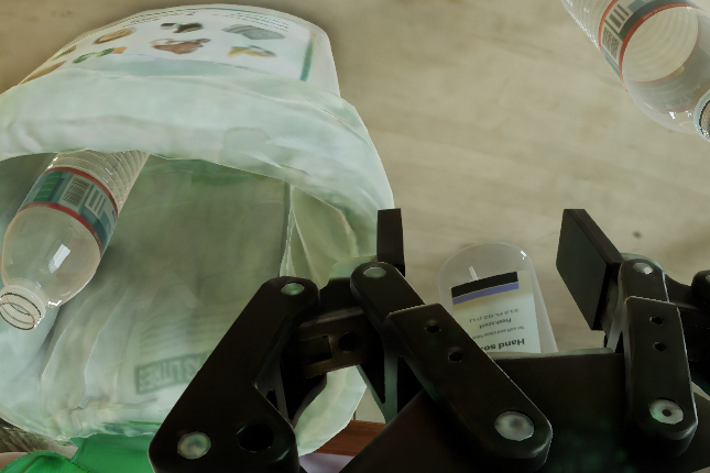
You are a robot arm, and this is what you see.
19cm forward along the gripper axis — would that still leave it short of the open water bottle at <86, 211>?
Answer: nope
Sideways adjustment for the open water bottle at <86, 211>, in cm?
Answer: 20.2cm left
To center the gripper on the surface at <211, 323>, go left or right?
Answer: left
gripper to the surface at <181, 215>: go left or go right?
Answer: left
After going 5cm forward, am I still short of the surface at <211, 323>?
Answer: yep
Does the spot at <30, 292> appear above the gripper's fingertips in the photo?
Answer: nope
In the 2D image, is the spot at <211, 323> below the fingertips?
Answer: yep
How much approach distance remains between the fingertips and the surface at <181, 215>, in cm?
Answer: 18.2cm
